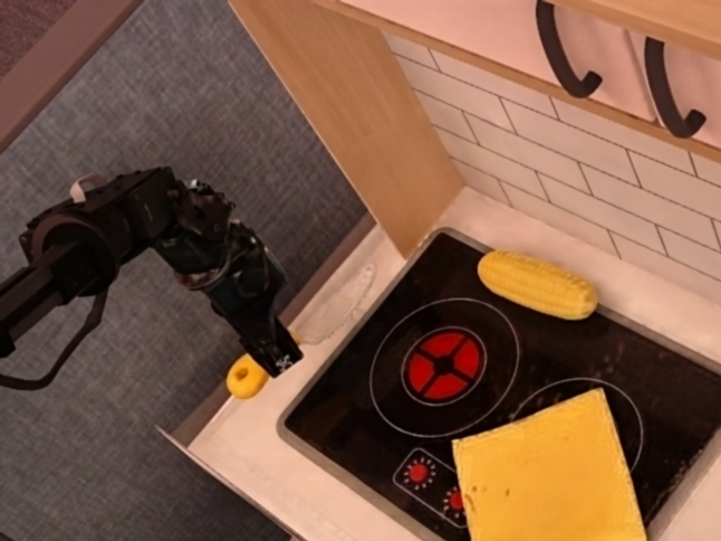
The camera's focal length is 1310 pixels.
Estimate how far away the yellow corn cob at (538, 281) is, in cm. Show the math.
Real size ≈ 3.3 cm
Opposite edges: (529, 307), (545, 261)
Size in the image = √((545 - 529)² + (307 - 261)²) = 49 px
Distance from the camera = focal length × real size / size in the image = 1310 × 3.3 / 49 = 88.2 cm
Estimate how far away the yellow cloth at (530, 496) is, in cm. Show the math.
Real size ≈ 10.5 cm
Opposite edges: (466, 518), (627, 465)
Size in the image = √((627 - 466)² + (518 - 465)²) = 169 px
Distance from the camera = focal length × real size / size in the image = 1310 × 10.5 / 169 = 81.4 cm
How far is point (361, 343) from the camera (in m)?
0.93
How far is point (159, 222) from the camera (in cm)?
74.0
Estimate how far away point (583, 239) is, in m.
0.91
